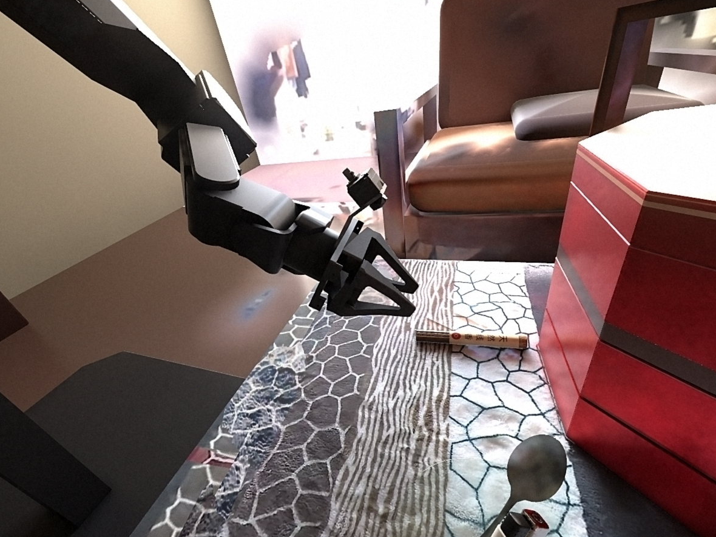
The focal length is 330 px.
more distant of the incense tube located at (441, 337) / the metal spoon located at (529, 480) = the incense tube
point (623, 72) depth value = 9.8 inches
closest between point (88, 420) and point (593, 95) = point (88, 420)
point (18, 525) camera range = 18.0 inches
